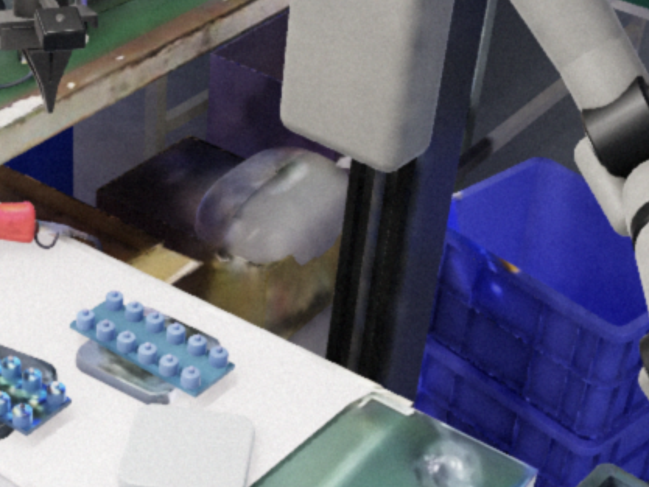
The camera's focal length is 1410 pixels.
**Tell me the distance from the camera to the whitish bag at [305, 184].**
~263 cm

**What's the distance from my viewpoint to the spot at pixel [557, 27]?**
~127 cm

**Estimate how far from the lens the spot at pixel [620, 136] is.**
~125 cm

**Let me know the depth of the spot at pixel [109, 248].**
~237 cm

